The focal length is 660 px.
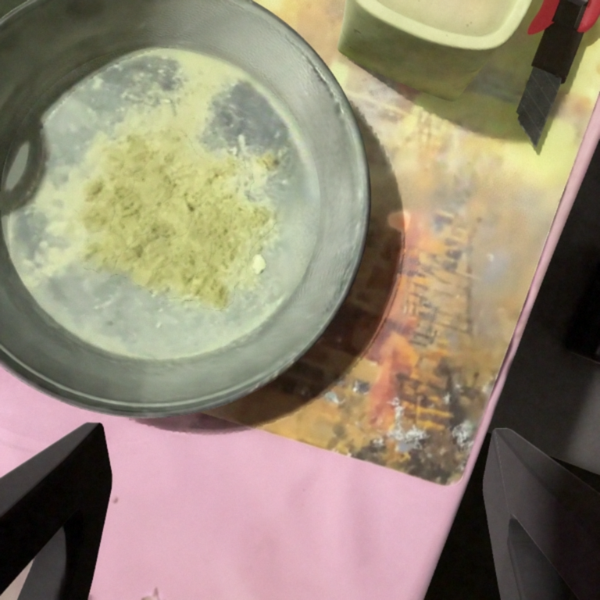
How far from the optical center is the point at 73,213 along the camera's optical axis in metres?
0.40

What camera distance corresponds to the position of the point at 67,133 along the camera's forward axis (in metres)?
0.39

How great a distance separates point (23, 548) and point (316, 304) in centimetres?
29.8

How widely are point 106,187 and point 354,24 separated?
168 mm

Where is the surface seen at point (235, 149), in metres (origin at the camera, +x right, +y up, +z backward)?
(-0.039, 0.090, -0.400)

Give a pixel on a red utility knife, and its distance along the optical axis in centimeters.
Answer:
(562, 23), 39.5 centimeters

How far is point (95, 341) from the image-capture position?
0.40m

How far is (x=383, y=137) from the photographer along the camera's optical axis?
1.345ft

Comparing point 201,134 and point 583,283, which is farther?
point 583,283

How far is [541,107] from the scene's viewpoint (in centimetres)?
40.4

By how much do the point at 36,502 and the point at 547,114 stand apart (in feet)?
1.29

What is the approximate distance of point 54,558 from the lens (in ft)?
0.33

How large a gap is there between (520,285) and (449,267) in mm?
48

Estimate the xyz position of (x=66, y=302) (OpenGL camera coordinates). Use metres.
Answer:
(-0.141, -0.002, -0.400)

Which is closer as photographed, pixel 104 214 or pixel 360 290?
pixel 104 214

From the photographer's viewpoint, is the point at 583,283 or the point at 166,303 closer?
the point at 166,303

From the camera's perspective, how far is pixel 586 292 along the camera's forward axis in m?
0.96

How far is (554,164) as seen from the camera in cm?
42.0
